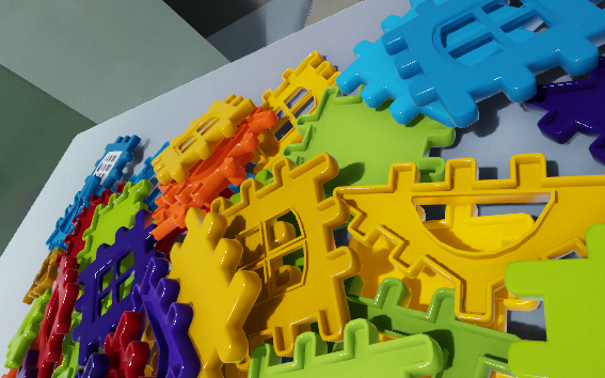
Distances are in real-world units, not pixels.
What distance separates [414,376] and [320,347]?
0.077 ft

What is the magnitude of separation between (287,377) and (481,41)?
106mm

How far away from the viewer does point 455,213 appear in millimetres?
107

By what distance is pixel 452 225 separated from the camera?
105 millimetres

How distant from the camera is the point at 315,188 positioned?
0.366 feet

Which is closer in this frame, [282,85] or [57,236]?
[282,85]

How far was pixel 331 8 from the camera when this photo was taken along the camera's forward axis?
0.897 metres

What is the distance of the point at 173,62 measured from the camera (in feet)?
3.524

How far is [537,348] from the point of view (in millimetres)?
70

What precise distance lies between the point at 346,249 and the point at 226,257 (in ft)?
0.108

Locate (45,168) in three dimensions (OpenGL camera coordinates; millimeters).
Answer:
(-523, 42, -838)

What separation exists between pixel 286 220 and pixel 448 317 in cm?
6.2

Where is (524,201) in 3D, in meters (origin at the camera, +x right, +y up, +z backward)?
(0.049, -0.003, -0.092)

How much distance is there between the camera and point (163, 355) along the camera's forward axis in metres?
0.117

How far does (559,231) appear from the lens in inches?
3.34

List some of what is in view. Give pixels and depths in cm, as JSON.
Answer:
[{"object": "yellow gable tile", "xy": [583, 199], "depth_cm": 8.6}, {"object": "dark blue gable tile", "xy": [577, 105], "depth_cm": 10.0}, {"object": "yellow plain tile", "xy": [222, 343], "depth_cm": 10.0}]

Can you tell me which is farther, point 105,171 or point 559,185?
point 105,171

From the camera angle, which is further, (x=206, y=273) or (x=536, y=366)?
(x=206, y=273)
